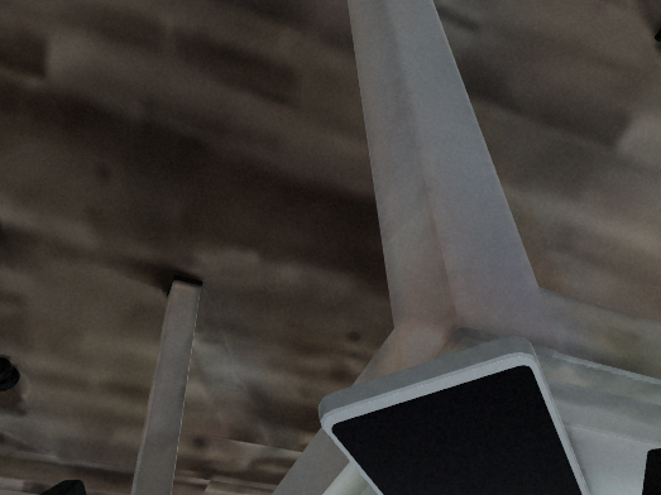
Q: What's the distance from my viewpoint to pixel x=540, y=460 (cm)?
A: 26.4 centimeters
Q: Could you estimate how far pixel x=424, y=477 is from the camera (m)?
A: 0.269 meters
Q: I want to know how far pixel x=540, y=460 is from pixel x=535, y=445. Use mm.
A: 12 millimeters
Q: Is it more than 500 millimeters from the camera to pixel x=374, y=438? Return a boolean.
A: False
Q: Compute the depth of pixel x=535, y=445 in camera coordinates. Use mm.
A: 256 millimeters
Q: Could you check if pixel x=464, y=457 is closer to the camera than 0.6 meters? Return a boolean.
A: True
